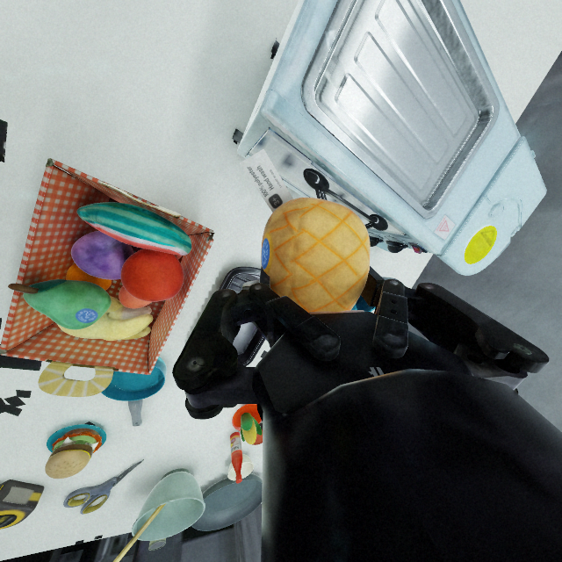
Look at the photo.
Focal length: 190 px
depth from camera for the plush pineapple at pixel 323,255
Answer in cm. approx. 11.6 cm
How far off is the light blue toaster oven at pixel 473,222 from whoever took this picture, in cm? approx. 29.1 cm
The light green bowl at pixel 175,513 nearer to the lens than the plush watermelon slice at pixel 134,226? no
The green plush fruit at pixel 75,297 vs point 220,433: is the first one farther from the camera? no
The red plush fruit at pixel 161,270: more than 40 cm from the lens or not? no
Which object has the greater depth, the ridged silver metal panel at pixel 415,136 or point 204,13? point 204,13
